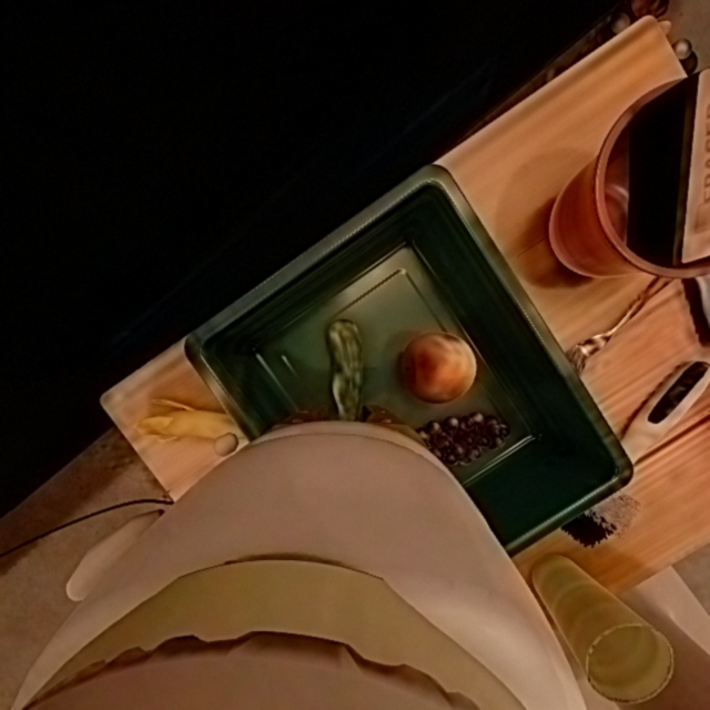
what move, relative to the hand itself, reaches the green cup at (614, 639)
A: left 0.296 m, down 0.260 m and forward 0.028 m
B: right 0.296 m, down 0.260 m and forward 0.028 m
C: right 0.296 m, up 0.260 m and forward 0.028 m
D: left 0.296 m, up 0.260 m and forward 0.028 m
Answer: B
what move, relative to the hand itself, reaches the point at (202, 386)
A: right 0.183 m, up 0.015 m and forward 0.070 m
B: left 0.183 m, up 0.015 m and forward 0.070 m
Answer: B
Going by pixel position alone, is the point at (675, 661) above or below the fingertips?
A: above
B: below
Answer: B
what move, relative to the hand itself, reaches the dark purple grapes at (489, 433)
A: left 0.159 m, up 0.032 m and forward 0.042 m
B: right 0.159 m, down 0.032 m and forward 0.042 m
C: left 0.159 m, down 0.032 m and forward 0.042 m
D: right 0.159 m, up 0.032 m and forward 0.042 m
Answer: B
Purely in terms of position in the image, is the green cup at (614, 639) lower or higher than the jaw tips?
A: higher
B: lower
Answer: B
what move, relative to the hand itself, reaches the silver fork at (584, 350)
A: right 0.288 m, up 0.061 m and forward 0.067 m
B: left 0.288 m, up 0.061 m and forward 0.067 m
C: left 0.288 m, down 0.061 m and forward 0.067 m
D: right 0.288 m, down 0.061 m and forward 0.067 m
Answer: A
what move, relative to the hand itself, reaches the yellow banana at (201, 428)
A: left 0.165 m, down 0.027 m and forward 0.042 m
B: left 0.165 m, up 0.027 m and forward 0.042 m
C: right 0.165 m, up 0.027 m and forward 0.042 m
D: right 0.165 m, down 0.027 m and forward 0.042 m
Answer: A
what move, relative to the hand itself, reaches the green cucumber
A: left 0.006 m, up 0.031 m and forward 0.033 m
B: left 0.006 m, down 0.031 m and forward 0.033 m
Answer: A
